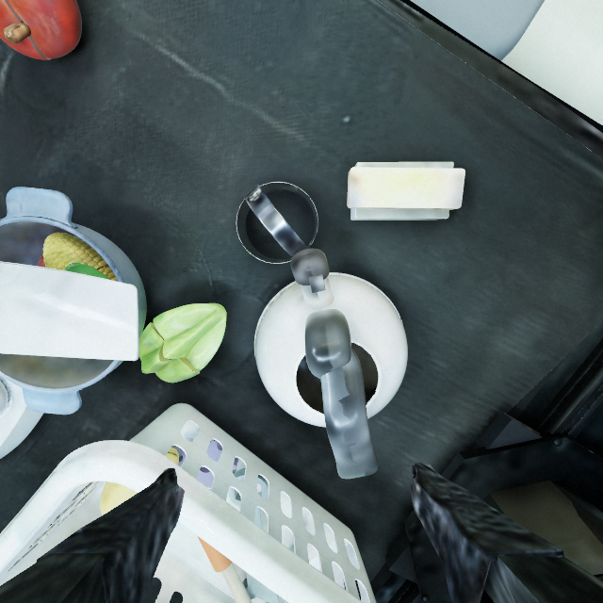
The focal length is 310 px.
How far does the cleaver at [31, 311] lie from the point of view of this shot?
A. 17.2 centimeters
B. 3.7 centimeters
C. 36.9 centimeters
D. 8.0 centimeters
A

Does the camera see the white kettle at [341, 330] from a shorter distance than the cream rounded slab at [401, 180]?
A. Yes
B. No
A

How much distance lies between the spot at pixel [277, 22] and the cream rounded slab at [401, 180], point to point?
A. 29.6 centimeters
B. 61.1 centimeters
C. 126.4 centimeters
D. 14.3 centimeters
D

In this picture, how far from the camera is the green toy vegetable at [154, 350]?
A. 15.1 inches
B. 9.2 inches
B

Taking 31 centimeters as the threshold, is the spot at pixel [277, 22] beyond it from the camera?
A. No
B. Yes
A

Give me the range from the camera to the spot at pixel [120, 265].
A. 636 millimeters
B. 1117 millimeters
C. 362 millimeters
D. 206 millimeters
D

